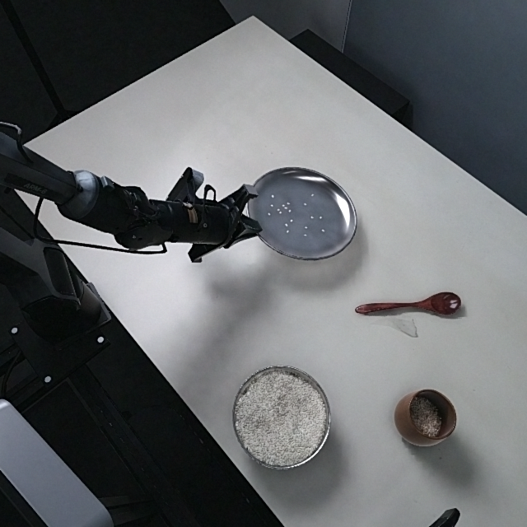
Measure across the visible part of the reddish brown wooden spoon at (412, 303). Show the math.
Real span ≈ 15.3 cm
Edge pixels: (370, 303), (460, 303)
Span in pixels = 460 - 370 = 90 px
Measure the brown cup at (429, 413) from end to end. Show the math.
Real span ≈ 8.6 cm
Edge pixels: (397, 430), (451, 403)
Span in pixels = sqrt((451 - 397)^2 + (430 - 403)^2) = 60 px
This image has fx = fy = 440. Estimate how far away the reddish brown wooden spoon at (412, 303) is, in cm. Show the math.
Distance from the camera = focal length * real span / span in pixels = 440 * 15.3 / 90 = 74.8 cm
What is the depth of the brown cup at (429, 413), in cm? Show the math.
Distance from the camera = focal length * real span / span in pixels = 440 * 8.6 / 60 = 63.1 cm
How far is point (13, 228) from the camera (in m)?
1.660
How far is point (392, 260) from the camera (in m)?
0.788
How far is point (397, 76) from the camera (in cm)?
126.8
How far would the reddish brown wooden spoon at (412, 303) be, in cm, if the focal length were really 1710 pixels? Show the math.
Distance from the camera = focal length * real span / span in pixels = 1710 * 15.3 / 90 = 290.7 cm
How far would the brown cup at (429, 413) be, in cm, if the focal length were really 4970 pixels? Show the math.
Distance from the camera = focal length * real span / span in pixels = 4970 * 8.6 / 60 = 712.4 cm
